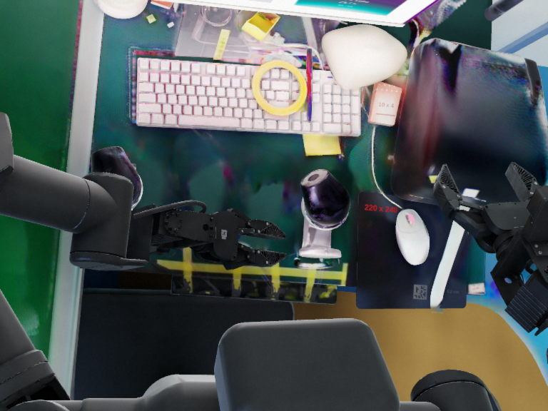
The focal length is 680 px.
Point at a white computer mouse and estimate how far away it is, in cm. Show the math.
Pixel: (408, 235)
Opposite edges: (407, 209), (418, 264)
Size in the image = √((418 − 407)² + (264 − 209)²) = 56 px
True size ≈ 10.9 cm
Distance from the camera = focal length × true size ÷ size in the image = 680 × 10.9 ÷ 56 = 132.4 cm
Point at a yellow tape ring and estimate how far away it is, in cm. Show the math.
Pixel: (265, 68)
Opposite edges: (279, 59), (279, 115)
Size in the image = 115 − 59 = 56 px
True size ≈ 10.5 cm
Distance from the camera = focal length × true size ÷ size in the image = 680 × 10.5 ÷ 56 = 127.5 cm
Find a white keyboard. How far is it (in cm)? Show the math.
Pixel: (163, 80)
Opposite edges: (247, 131), (250, 65)
Size in the image = √((250 − 247)² + (131 − 65)²) = 66 px
True size ≈ 12.4 cm
Distance from the camera = focal length × true size ÷ size in the image = 680 × 12.4 ÷ 66 = 127.8 cm
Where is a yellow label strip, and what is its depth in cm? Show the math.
Pixel: (218, 53)
Opposite edges: (216, 59), (226, 30)
Size in the image = √((226 − 216)² + (59 − 30)²) = 31 px
True size ≈ 6.0 cm
Distance from the camera = focal length × true size ÷ size in the image = 680 × 6.0 ÷ 31 = 131.6 cm
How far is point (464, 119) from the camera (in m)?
1.193
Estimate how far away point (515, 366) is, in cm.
216.3
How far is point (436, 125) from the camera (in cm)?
118.5
